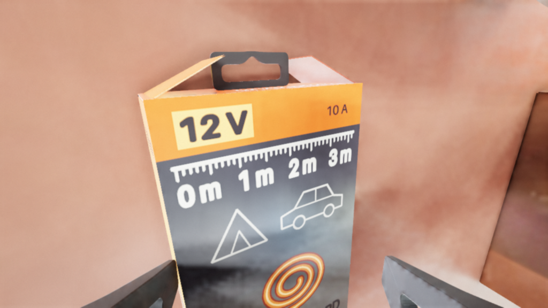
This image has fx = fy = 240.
d_depth(point (333, 23), point (287, 160)): 2 in.
closer: point (364, 26) or the extension cord box at (286, 207): The extension cord box at (286, 207).
point (406, 226) compared to point (431, 25), nearer: Point (431, 25).
point (378, 20) range from camera: 7 in.
